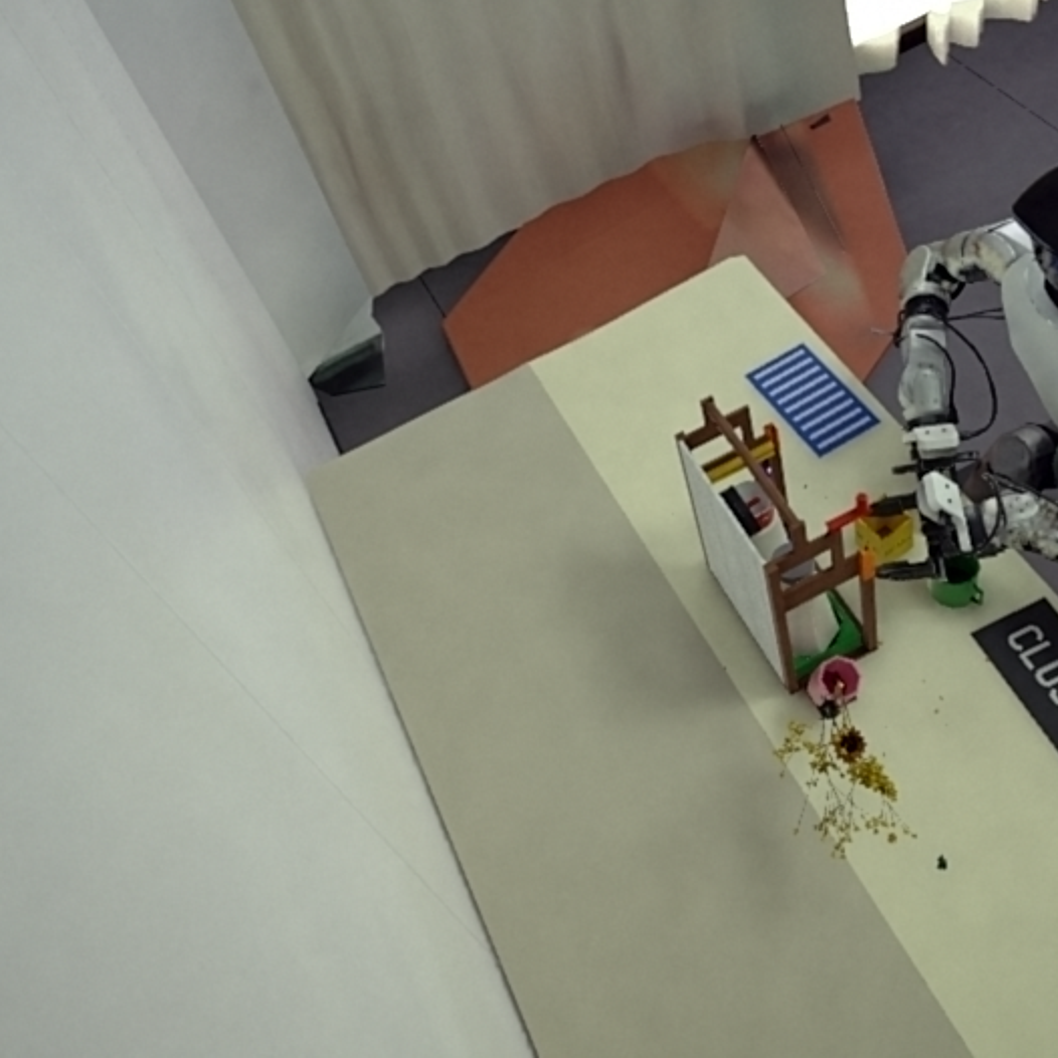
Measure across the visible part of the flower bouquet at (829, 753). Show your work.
Actual size ≈ 6.4 cm
Edge pixels: (808, 764), (864, 736)
Apparent size = √((864 - 808)² + (764 - 736)²) = 63 px
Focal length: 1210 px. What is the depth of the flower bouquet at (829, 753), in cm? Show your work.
Distance from the camera = focal length · actual size / apparent size = 1210 · 6.4 / 63 = 122.9 cm
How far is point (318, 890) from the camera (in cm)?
77.2
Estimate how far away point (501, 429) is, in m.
1.819
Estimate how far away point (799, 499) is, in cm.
162.4
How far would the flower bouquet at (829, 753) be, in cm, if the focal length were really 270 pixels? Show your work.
Distance from the camera = focal length · actual size / apparent size = 270 · 6.4 / 63 = 27.4 cm
